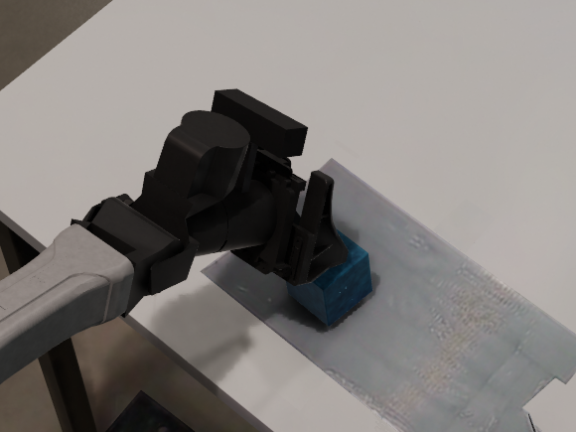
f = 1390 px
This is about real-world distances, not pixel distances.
1. If I drew a straight line from the spot at pixel x=475, y=238 to the spot at pixel x=500, y=169, how long would it be?
0.3 ft
2. Checking: how far is the spot at pixel x=102, y=268 from the spot at pixel x=408, y=8?
2.1 ft
3. Of the spot at pixel x=408, y=8 and the spot at pixel x=202, y=234, is the latter farther from the camera? Return a boolean.
false
